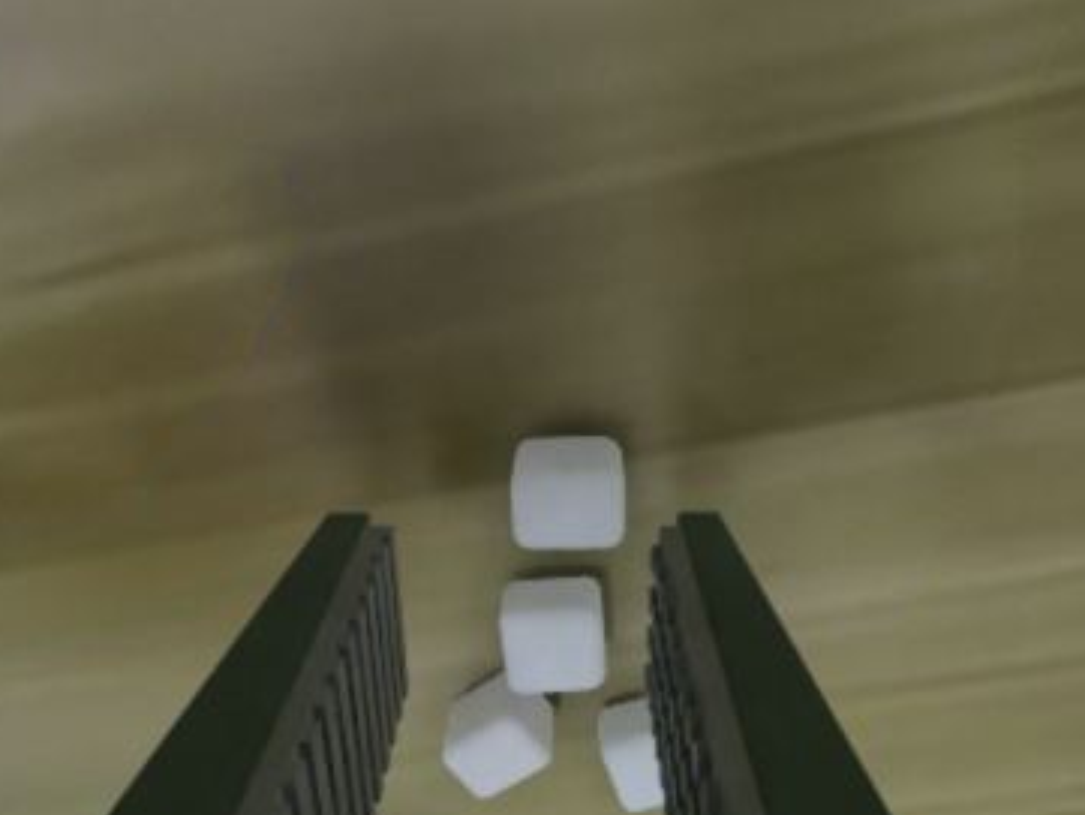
What gripper opening do I need for the sugar cube near (560, 608), in cm? Answer in a sentence.
It's about 1.6 cm across.

Estimate the white sugar cube near (575, 494)'s real width, not how big it looks in the image. Report lengths in cm. Answer in a sentence.
I'd put it at 1.6 cm.

